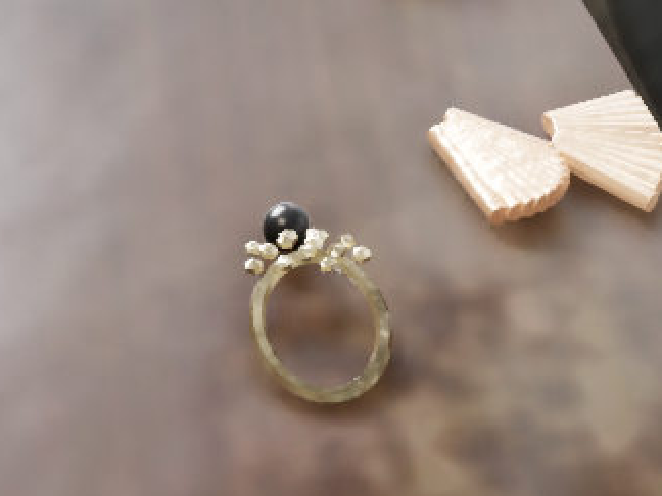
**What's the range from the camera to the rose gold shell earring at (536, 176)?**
approximately 366 millimeters

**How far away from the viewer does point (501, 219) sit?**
approximately 365 millimeters

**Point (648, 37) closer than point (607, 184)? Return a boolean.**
true

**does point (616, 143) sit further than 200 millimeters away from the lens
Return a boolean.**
true

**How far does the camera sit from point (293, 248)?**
approximately 357 millimeters

